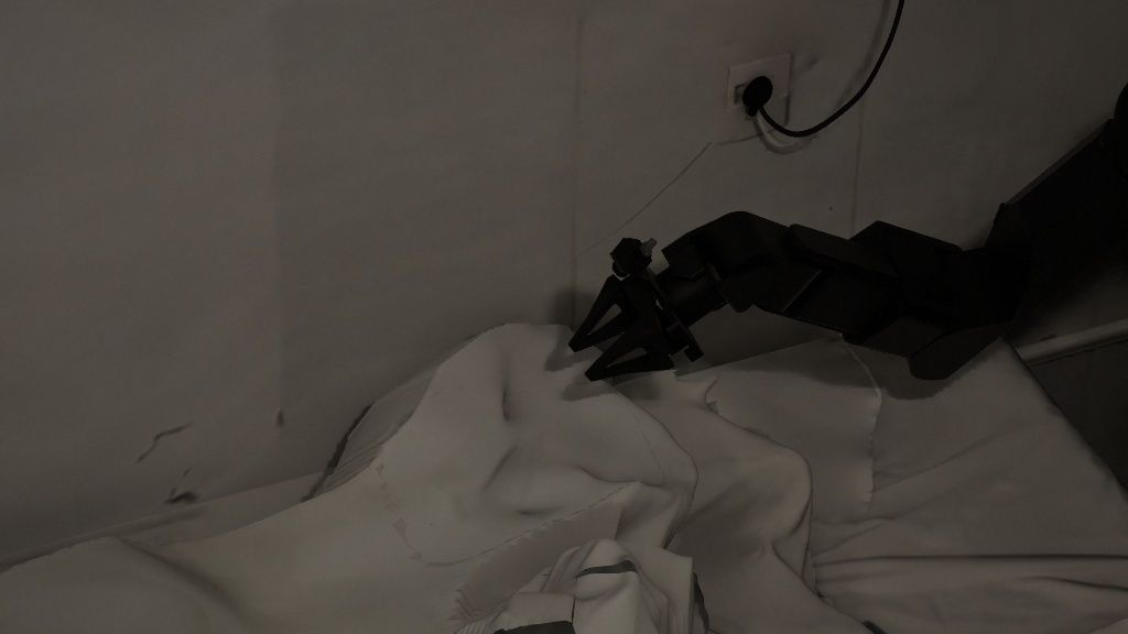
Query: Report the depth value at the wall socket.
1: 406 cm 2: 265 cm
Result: 1: 406 cm
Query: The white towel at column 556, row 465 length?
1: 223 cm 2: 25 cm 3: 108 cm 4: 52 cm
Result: 2: 25 cm
